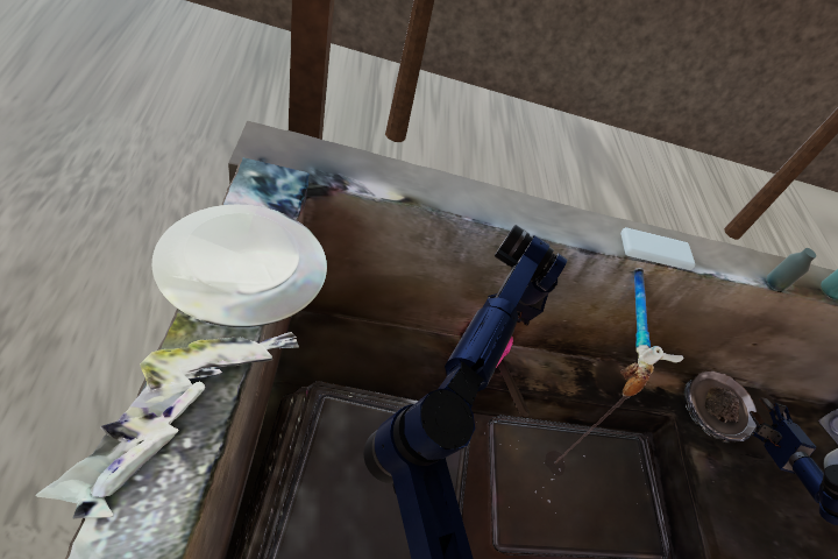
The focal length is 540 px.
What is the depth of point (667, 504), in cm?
141.9
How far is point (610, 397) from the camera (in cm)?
143.9
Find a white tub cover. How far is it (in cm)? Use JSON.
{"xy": [251, 277], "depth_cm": 80.0}
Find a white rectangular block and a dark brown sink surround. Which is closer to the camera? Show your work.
White rectangular block: at (670, 252), depth: about 120.1 cm
Dark brown sink surround: at (683, 499), depth: about 136.4 cm
Compare the depths: 120.1 < 136.4
Answer: white rectangular block
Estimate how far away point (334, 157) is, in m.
1.054
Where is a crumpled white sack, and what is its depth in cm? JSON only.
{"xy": [150, 427], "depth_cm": 64.0}
